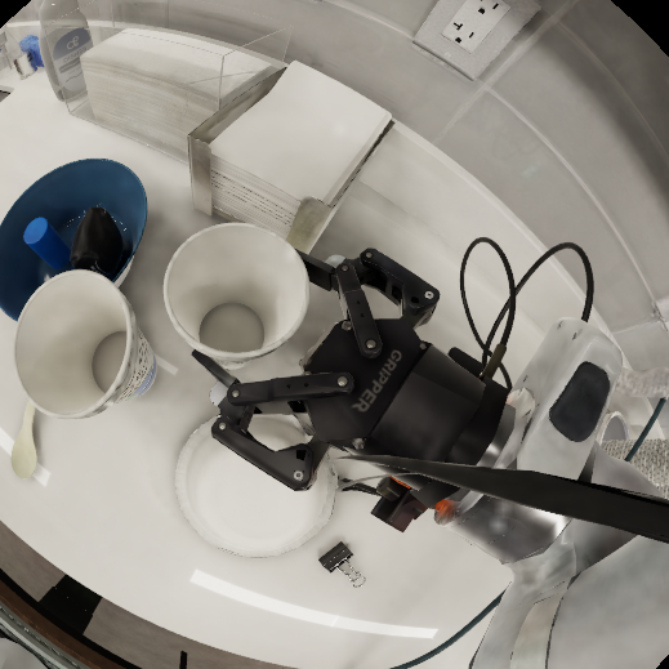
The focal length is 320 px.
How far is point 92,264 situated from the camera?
22.5 centimetres

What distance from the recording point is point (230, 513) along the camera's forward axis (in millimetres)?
215

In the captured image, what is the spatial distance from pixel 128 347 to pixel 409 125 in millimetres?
351

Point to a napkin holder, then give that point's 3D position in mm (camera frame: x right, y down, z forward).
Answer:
[111, 71], at (-238, -299, 199)

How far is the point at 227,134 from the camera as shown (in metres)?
0.23

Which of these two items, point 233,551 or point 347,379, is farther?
point 233,551

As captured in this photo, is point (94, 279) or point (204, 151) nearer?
point (94, 279)

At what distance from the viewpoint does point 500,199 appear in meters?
0.33

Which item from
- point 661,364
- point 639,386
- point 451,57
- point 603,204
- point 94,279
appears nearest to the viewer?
point 94,279

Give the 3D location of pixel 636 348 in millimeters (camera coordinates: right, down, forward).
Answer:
(508, 12, 360)

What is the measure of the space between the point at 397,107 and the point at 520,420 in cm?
33.3

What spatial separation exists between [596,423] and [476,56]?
1.005ft

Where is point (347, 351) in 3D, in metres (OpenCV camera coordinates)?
(0.007, 0.009, 0.171)

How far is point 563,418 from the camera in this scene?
9.9 centimetres

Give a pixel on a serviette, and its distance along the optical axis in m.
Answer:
(299, 152), 0.255 m

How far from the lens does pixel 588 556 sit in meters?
0.08

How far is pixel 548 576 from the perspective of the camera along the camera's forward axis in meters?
0.09

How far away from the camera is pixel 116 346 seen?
0.23m

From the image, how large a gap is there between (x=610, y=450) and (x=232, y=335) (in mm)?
678
